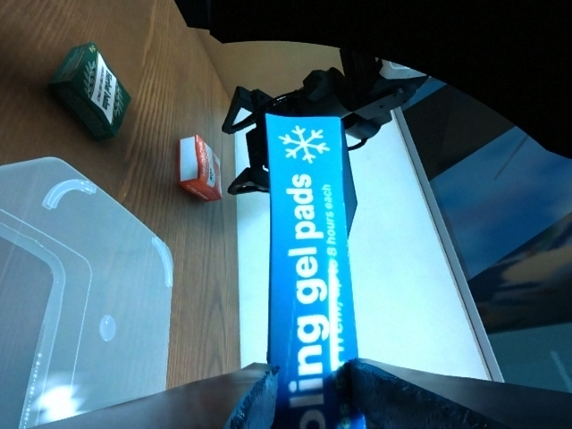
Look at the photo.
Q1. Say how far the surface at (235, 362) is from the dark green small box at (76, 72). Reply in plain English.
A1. Somewhere around 46.1 cm.

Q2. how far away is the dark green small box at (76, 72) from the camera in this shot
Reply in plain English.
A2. Its depth is about 30.5 cm.

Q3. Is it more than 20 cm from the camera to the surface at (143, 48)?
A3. yes

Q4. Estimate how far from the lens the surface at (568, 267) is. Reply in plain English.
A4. I'd estimate 59.9 cm.

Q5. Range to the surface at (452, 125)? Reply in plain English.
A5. It's 79.1 cm away.

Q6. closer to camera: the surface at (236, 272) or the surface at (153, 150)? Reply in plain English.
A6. The surface at (153, 150) is closest.

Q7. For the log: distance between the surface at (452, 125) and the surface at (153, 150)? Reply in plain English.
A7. Somewhere around 62.4 cm.

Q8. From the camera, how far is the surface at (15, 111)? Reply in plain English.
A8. Estimated at 27.0 cm.

